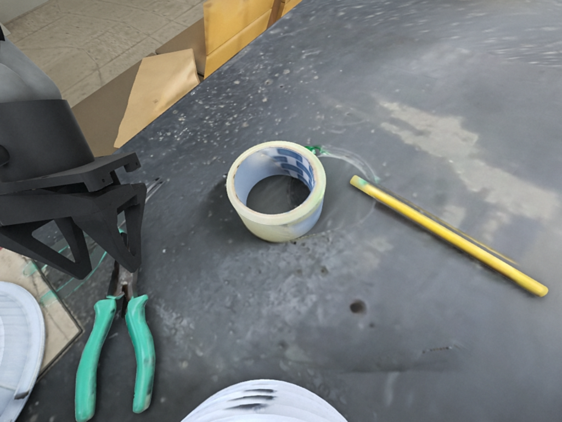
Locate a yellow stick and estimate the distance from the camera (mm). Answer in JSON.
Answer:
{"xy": [512, 276], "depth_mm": 221}

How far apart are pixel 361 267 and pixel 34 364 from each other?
1.067 ft

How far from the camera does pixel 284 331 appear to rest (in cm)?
22.3

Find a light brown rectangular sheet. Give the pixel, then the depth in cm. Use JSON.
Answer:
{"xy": [62, 322], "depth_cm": 23.7}

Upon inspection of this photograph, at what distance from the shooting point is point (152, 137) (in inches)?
13.65

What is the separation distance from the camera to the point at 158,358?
22.1cm

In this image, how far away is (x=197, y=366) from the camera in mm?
216

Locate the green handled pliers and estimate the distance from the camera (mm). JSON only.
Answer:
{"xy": [144, 354], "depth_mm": 213}

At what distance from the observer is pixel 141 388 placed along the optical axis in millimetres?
204

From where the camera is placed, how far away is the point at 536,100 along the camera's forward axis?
0.326m

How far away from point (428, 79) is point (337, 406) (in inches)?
17.23

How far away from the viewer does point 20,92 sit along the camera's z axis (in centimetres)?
14.6

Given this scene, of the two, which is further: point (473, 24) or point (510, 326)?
point (473, 24)

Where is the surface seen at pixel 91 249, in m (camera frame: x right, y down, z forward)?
(-0.222, 0.045, 0.274)

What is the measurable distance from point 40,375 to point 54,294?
0.074 metres

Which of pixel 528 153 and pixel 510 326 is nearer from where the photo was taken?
pixel 510 326

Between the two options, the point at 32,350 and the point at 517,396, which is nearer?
the point at 517,396

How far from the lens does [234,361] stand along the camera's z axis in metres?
0.216

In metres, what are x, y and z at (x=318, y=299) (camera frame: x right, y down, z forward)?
(0.038, 0.088, 0.234)

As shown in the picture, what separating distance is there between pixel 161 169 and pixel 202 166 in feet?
0.190
